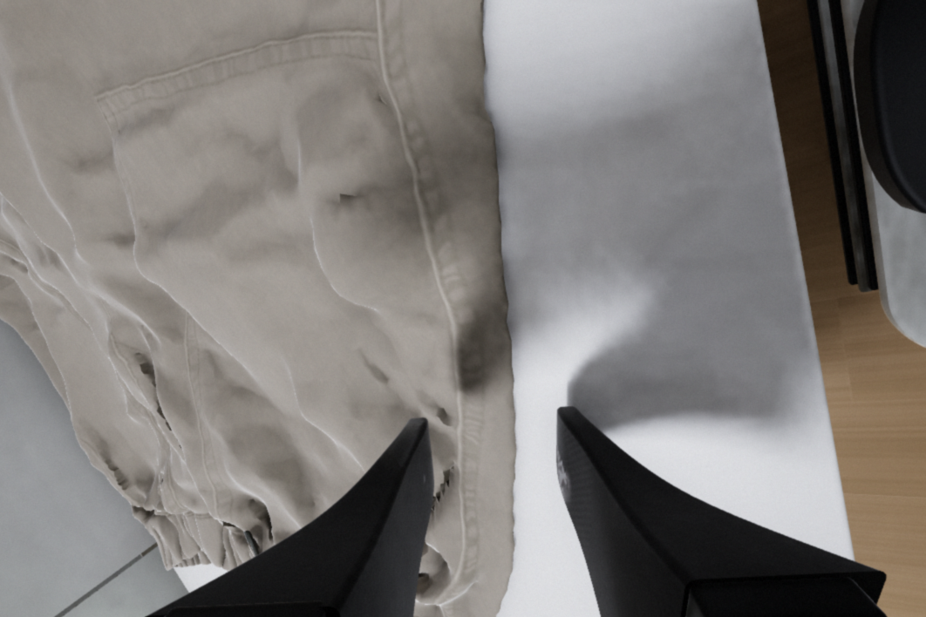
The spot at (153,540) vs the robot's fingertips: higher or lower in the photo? In the photo, the spot at (153,540) appears lower than the robot's fingertips.
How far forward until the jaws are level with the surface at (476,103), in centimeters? Approx. 1.1 cm.
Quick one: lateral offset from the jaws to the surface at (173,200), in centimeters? Close to 12.7 cm to the left.
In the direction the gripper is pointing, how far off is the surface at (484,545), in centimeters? Close to 1.8 cm.
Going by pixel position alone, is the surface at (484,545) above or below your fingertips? In the picture, the surface at (484,545) is below the fingertips.
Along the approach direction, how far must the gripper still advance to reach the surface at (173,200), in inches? 2.6 in more.
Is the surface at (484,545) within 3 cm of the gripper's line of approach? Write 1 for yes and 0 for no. 0
